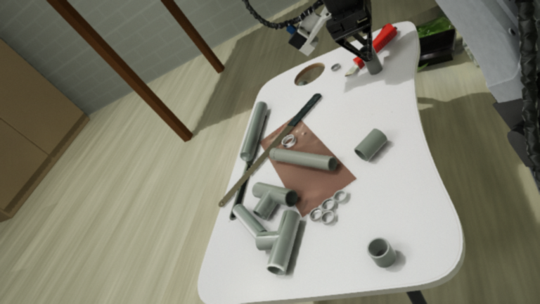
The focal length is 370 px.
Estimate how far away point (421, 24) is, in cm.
110.3
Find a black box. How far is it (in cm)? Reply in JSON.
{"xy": [441, 46], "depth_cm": 93.4}
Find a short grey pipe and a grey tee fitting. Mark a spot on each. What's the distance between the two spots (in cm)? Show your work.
Short grey pipe: pixel (390, 259), depth ≈ 40.2 cm
Grey tee fitting: pixel (276, 260), depth ≈ 47.2 cm
Gap across the image ≈ 12.5 cm
Depth gap = 47.2 − 40.2 = 7.0 cm
Straight-line distance = √(gap across the image² + depth gap²) = √(12.5² + 7.0²) = 14.3 cm
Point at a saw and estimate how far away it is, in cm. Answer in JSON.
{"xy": [238, 185], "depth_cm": 67.0}
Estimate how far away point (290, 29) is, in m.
0.652
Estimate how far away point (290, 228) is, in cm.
50.2
